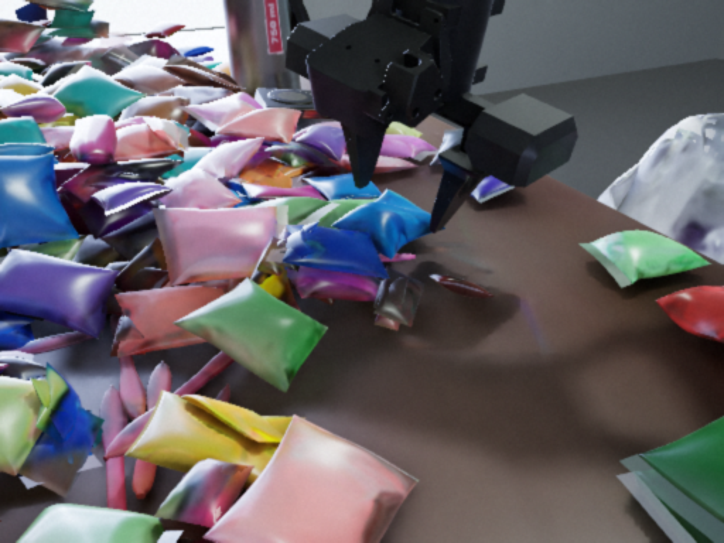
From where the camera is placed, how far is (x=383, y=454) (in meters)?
0.302

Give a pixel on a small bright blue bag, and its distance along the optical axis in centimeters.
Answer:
[379, 221], 45.2 centimeters

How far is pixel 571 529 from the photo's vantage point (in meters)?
0.265

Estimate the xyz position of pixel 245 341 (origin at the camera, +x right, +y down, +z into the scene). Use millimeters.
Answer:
(-59, 35, 345)

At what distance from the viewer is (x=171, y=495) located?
0.818 feet

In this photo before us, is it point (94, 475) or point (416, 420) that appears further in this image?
point (416, 420)

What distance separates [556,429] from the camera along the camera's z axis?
0.314 meters

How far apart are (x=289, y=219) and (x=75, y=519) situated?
25.0 cm

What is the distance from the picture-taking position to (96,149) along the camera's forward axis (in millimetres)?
430

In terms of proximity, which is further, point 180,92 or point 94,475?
point 180,92

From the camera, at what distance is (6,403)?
28.7cm

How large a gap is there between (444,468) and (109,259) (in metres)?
0.250

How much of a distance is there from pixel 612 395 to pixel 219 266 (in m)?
0.225

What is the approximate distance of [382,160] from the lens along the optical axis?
589mm

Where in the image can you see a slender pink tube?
(153, 389)

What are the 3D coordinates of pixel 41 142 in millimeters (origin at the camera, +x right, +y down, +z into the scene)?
(-209, -84, 449)

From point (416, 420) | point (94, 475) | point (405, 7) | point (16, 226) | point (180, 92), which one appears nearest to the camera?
point (94, 475)

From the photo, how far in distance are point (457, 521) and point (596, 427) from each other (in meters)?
0.088

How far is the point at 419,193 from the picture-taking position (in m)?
0.569

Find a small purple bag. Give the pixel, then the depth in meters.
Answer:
(62, 301), 0.383 meters

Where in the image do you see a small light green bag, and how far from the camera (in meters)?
(632,246), 0.428 meters
